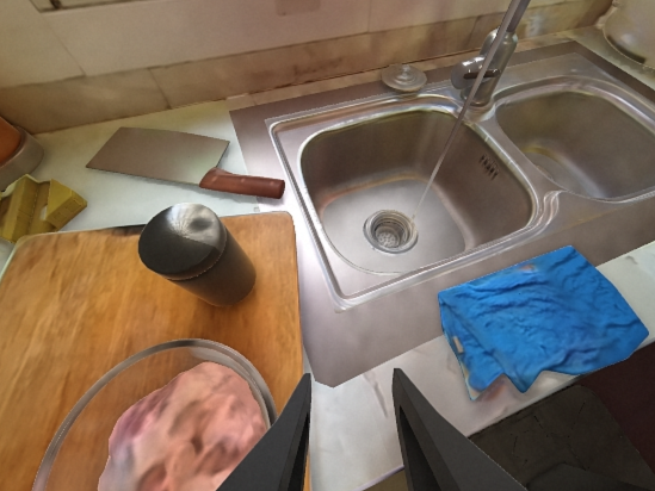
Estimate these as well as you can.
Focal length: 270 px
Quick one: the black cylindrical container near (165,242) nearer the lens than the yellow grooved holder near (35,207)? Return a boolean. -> true
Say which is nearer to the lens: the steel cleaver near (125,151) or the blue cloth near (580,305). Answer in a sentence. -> That's the blue cloth.
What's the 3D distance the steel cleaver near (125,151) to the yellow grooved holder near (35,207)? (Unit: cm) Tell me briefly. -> Estimated: 13.2 cm.
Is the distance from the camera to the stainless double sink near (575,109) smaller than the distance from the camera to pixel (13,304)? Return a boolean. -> false
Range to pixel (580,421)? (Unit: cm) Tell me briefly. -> About 70.6 cm.
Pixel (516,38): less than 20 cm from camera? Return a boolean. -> false
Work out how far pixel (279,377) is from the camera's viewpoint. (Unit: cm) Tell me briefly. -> 25.2 cm.
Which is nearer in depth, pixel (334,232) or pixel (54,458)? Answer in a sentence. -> I'd say pixel (54,458).
